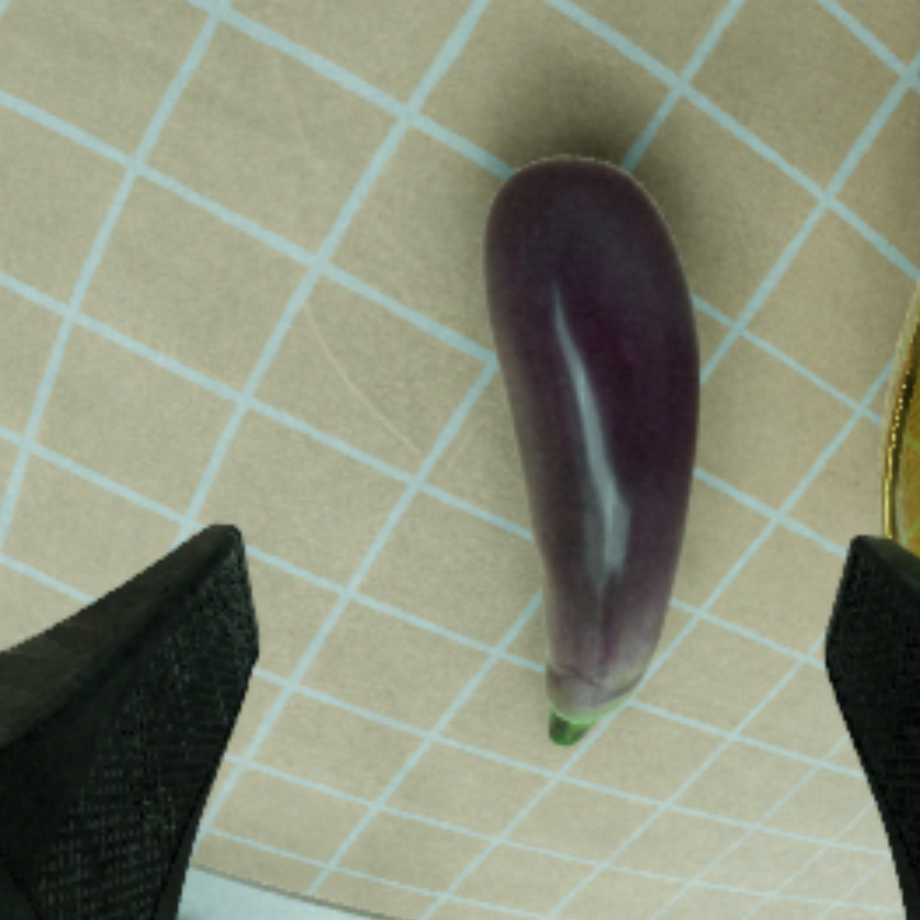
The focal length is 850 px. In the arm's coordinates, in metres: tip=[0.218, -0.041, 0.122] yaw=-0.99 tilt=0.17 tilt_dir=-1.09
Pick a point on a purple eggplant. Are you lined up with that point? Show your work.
Purple eggplant: pixel (624, 466)
Where the gripper would land: (480, 357)
Offset right in the picture ≈ 0.024 m
Offset up in the picture ≈ -0.009 m
Picture right, in the arm's axes = (cos(yaw), sin(yaw)) = (cos(-0.99), sin(-0.99)) = (0.549, -0.836)
Picture up, in the arm's axes = (-sin(yaw), cos(yaw)) = (0.836, 0.549)
Move = offset right × picture right + offset up × picture up = 0.024 × (0.549, -0.836) + (-0.009) × (0.836, 0.549) = (0.006, -0.025) m
New position = tip + move = (0.218, -0.041) + (0.006, -0.025) = (0.224, -0.066) m
Length of the move = √(0.006² + (-0.025)²) = 0.026 m
Lined up (within 0.02 m)? 0.026 ≥ 0.02, so no
